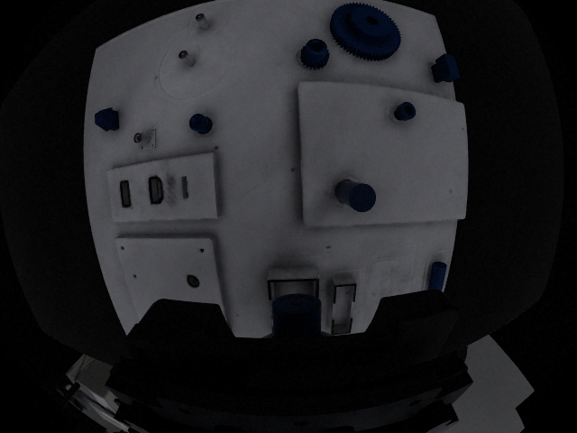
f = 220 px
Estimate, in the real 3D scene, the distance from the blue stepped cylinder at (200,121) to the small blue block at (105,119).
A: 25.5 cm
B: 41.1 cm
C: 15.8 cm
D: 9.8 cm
D: 9.8 cm
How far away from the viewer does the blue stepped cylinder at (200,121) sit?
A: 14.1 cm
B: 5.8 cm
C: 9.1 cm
A: 14.1 cm
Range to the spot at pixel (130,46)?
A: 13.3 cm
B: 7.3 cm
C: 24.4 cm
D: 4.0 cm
A: 13.3 cm
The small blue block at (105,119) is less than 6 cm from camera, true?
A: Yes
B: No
B: No
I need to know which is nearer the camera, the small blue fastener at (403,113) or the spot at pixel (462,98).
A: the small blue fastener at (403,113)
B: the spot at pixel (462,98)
A: the small blue fastener at (403,113)
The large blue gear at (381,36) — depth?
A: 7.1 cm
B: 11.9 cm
B: 11.9 cm
